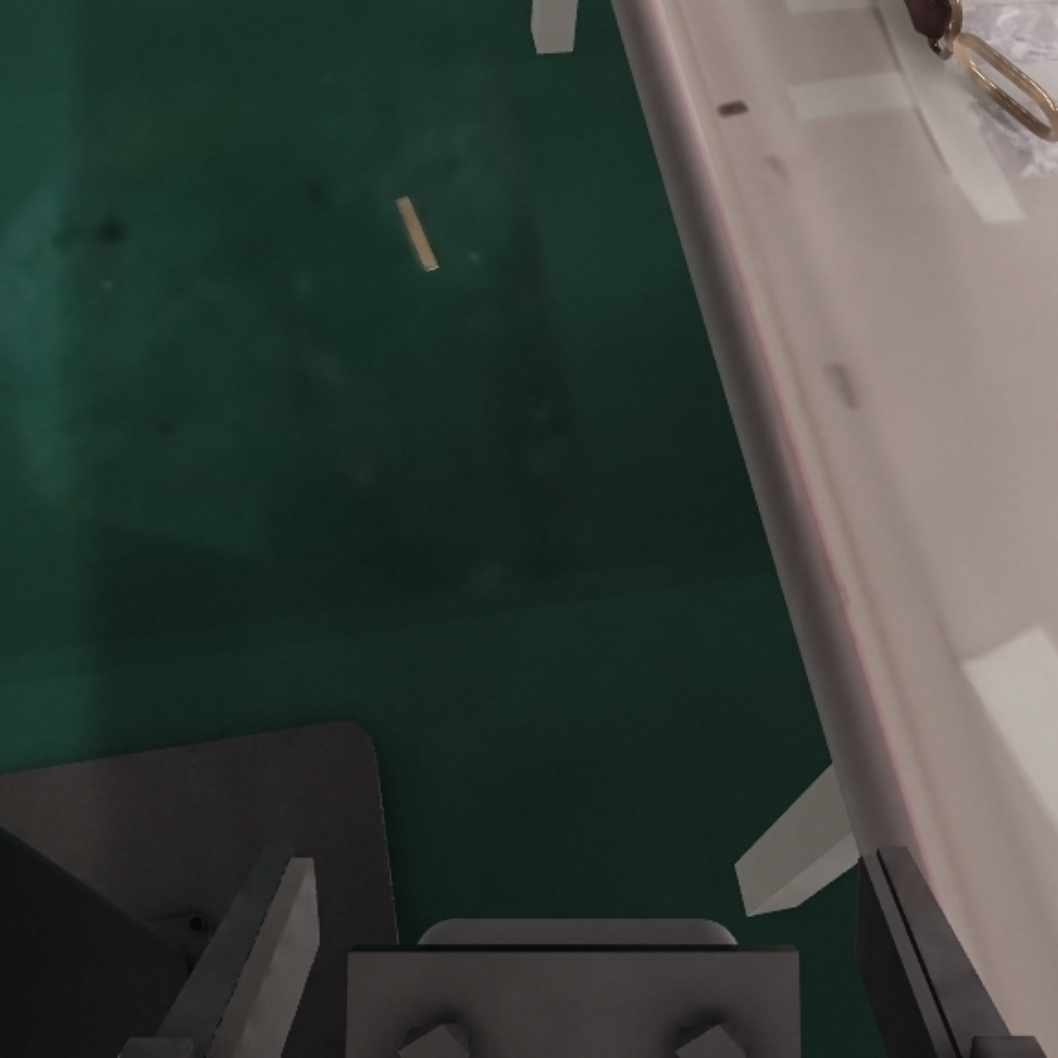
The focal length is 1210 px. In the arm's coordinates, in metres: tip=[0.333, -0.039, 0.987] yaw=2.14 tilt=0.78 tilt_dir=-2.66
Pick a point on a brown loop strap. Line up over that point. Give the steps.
Brown loop strap: pixel (941, 13)
Going straight down, the gripper lands: below the image
Error right in the image ≈ 0.109 m
Error up in the image ≈ 0.269 m
Image right, in the arm's axes = (cos(yaw), sin(yaw)) = (cos(2.14), sin(2.14)) = (-0.539, 0.842)
Image up, in the arm's axes = (-sin(yaw), cos(yaw)) = (-0.842, -0.539)
Move = error right × image right + error up × image up = 0.109 × (-0.539, 0.842) + 0.269 × (-0.842, -0.539) = (-0.285, -0.053) m
Target = tip + move = (0.333, -0.039) + (-0.285, -0.053) = (0.048, -0.092) m
Distance to move = √((-0.285)² + (-0.053)²) = 0.290 m
Lined up already (within 0.02 m)? 0.290 ≥ 0.02, so no
